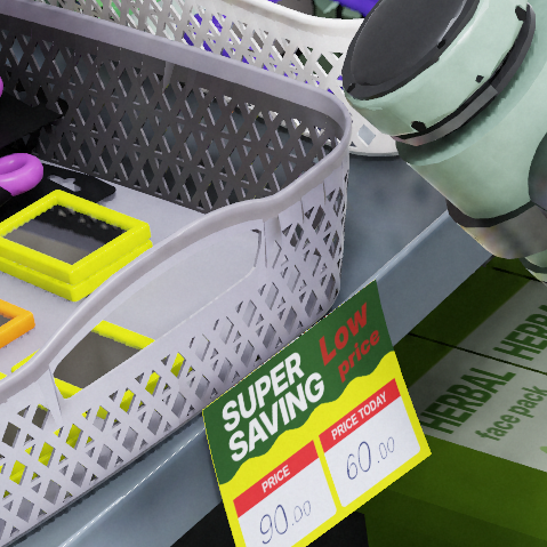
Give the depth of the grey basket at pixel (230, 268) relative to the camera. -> About 1.26m.
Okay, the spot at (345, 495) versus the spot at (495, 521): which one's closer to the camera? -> The spot at (345, 495).
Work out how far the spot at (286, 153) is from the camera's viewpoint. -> About 1.25m.
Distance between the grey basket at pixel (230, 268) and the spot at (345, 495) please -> About 0.10m.
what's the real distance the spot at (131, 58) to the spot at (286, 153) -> About 0.08m.
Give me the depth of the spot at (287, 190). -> About 1.16m.
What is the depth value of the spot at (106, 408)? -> About 1.13m.
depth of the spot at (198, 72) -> About 1.27m.
